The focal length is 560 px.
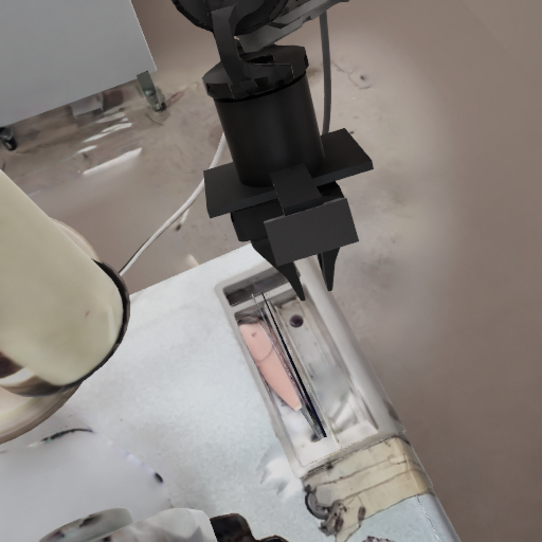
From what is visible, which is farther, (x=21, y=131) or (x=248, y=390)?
(x=21, y=131)

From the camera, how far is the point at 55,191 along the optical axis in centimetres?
152.2

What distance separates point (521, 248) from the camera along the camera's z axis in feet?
4.347

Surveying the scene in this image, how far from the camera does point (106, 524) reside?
0.345 meters

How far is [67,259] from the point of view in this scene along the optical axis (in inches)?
8.65

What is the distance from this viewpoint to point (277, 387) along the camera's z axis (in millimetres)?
477

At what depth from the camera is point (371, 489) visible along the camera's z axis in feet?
1.419

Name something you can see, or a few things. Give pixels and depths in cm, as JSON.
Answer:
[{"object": "black tweezers", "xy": [318, 425], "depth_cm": 46.7}, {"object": "white cord", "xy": [145, 245], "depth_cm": 50.7}]

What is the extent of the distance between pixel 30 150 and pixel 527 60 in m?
1.417

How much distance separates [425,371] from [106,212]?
89.2 cm

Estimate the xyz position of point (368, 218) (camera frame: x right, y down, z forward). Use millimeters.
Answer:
(244, -130, 1396)

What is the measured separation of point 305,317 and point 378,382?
88 mm

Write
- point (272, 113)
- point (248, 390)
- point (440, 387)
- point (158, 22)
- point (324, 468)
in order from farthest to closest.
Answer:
1. point (158, 22)
2. point (440, 387)
3. point (248, 390)
4. point (324, 468)
5. point (272, 113)

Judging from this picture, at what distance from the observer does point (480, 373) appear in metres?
1.212

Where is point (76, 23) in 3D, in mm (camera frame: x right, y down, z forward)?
(-461, -587, 1331)

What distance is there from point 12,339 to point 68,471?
29.9 centimetres

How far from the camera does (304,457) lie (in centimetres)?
46.0

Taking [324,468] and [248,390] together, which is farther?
[248,390]
